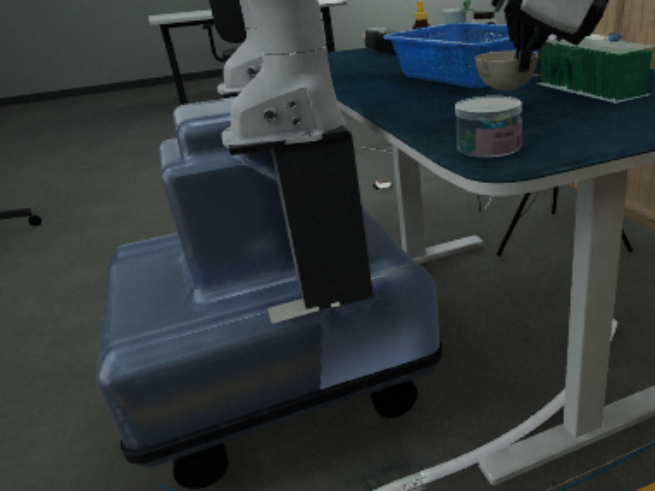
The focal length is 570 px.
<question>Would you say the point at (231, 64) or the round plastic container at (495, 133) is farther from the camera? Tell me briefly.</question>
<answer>The point at (231, 64) is farther.</answer>
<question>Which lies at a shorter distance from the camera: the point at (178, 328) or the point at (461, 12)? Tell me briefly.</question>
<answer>The closer one is the point at (178, 328).</answer>
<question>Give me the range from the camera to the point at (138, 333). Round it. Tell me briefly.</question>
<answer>That's 1.3m.</answer>
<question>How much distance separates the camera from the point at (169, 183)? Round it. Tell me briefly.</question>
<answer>1.2m or so.</answer>
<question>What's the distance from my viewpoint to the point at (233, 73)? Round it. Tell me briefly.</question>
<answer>The point at (233, 73) sits about 1.5m away.</answer>
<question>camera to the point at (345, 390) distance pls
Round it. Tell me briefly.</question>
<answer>Close to 1.3m.</answer>
